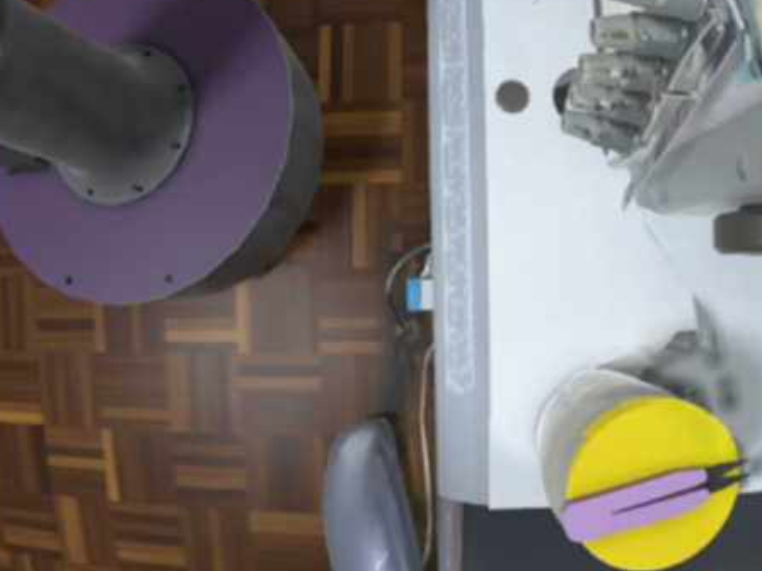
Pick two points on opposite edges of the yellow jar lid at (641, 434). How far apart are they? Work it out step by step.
True size ≈ 4.6 cm
Opposite edges: (634, 398), (651, 475)
Size in pixels = √((651 − 634)² + (475 − 398)²) = 79 px
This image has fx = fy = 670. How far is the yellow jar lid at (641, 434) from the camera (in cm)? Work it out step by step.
Distance = focal length × true size / size in pixels = 670 × 4.6 / 79 = 39.0 cm
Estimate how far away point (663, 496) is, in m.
0.37
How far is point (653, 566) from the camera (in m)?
0.37
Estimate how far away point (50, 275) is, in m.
0.93
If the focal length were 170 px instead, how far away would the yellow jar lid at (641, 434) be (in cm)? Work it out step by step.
Distance = focal length × true size / size in pixels = 170 × 4.6 / 79 = 9.9 cm
